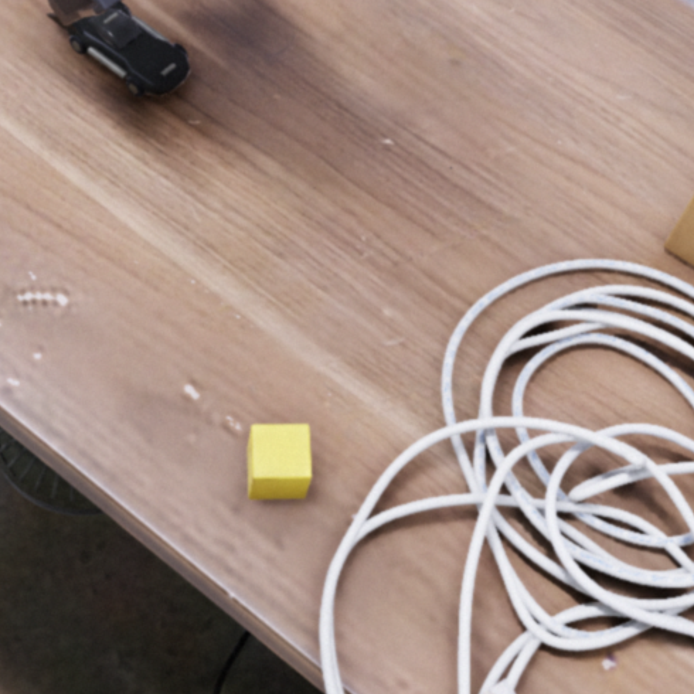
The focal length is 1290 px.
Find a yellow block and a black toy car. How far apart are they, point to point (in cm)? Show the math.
Yellow block: pixel (279, 448), depth ≈ 54.8 cm
Black toy car: pixel (99, 37), depth ≈ 66.0 cm
Gap across the image ≈ 22.2 cm
Depth gap = 66.0 - 54.8 = 11.2 cm
Distance = sqrt(gap across the image^2 + depth gap^2) = sqrt(22.2^2 + 11.2^2) = 24.9 cm
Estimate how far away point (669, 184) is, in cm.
70.3
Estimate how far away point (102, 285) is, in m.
0.600
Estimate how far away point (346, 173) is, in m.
0.662
